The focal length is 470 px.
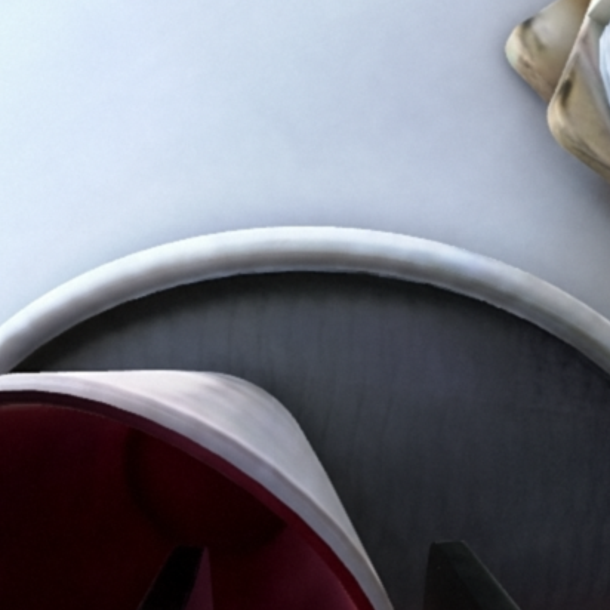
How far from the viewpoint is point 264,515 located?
0.477ft

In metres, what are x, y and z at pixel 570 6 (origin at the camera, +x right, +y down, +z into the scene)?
(0.125, -0.144, 0.167)

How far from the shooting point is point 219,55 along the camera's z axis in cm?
18.6

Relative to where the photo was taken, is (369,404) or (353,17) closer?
(369,404)

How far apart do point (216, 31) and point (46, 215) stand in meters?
0.112

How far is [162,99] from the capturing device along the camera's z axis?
0.186m

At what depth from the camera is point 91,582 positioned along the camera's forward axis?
4.09 inches

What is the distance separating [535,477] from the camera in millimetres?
147

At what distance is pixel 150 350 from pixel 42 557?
80 millimetres

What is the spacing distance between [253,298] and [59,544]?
0.320 feet

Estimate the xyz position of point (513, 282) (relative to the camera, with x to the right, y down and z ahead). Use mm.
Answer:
(65, -8, 137)

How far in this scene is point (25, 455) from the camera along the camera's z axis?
89 millimetres

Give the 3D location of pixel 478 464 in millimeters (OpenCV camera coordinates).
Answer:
(61, 54, 148)

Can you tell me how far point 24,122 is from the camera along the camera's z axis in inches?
7.49

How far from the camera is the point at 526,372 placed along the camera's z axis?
14.9cm

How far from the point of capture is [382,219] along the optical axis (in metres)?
0.178

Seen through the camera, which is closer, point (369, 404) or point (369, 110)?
point (369, 404)

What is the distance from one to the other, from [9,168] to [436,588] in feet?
0.774

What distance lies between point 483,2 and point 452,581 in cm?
23.1

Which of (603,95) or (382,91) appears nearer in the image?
(603,95)
